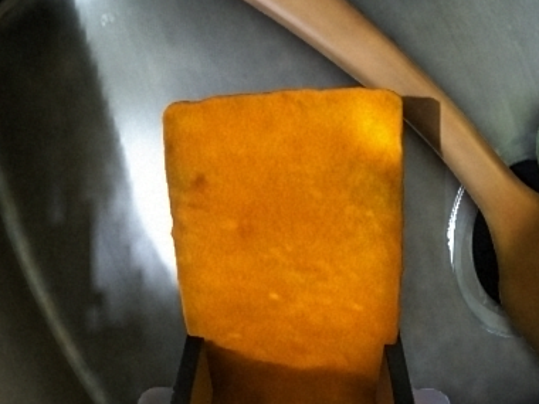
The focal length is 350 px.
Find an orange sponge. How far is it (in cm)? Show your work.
Pixel: (324, 294)
Edge pixels: (176, 261), (402, 252)
Span in the image = √((402 - 176)² + (261 - 252)²) = 226 px
True span ≈ 7.0 cm
Distance = focal length × true span / span in the image = 350 × 7.0 / 226 = 10.8 cm
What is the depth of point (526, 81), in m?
0.144
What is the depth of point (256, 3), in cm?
13.1
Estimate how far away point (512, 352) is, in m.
0.176
